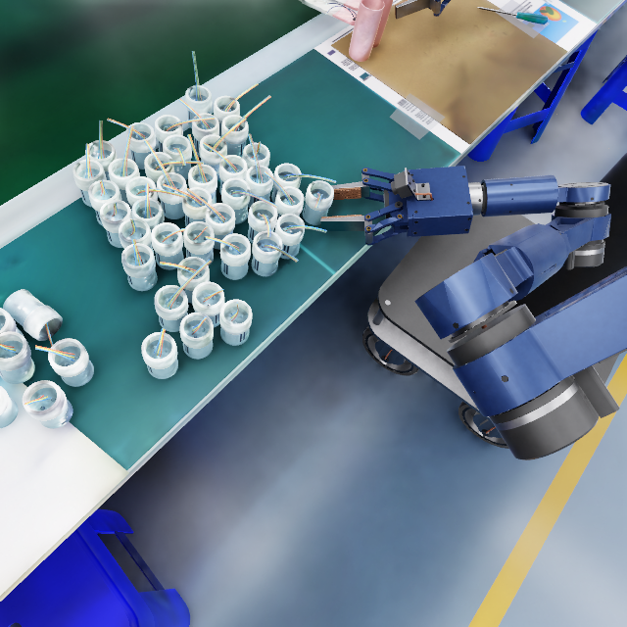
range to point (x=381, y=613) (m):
1.255
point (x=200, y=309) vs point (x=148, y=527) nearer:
point (x=200, y=309)
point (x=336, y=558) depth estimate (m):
1.294
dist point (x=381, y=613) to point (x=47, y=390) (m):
1.036
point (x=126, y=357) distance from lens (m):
0.613
